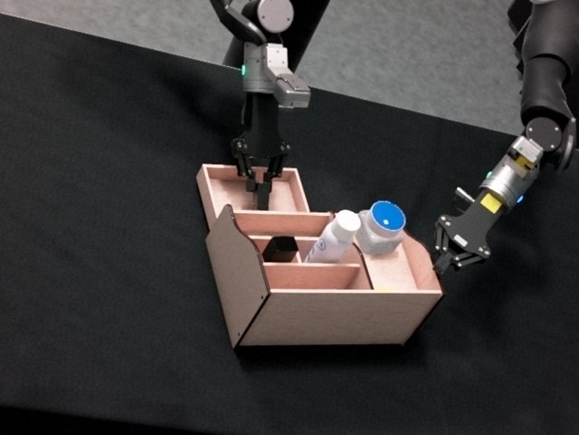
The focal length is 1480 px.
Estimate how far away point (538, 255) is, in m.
2.434
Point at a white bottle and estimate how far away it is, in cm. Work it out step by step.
Location: (331, 251)
Opposite edges: (316, 242), (341, 259)
Span in the image = √((341 - 316)² + (259 - 242)²) = 30 px
True span ≈ 4.3 cm
Depth = focal length × true span / span in the image = 1480 × 4.3 / 30 = 212.1 cm
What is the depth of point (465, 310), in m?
2.297
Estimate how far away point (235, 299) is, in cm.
207.9
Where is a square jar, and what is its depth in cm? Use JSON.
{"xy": [382, 245], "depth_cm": 215.6}
